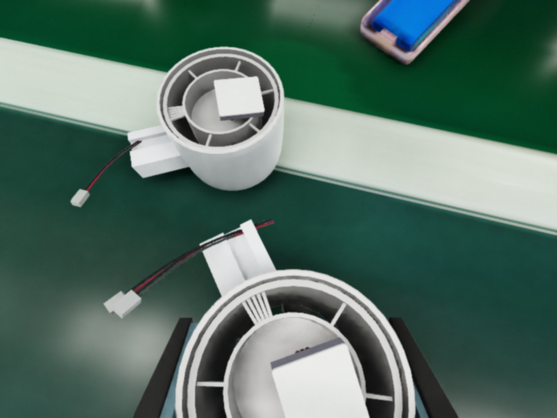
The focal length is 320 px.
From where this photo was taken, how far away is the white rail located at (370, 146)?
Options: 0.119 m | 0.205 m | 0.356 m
0.205 m
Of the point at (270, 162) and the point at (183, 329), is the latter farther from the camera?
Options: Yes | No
No
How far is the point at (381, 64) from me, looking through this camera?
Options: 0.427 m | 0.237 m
0.237 m
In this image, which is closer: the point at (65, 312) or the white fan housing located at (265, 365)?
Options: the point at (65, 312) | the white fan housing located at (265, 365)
the white fan housing located at (265, 365)
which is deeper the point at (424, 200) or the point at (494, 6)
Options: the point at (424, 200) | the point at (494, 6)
the point at (494, 6)
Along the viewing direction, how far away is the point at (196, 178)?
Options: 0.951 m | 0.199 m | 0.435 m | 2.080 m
0.199 m
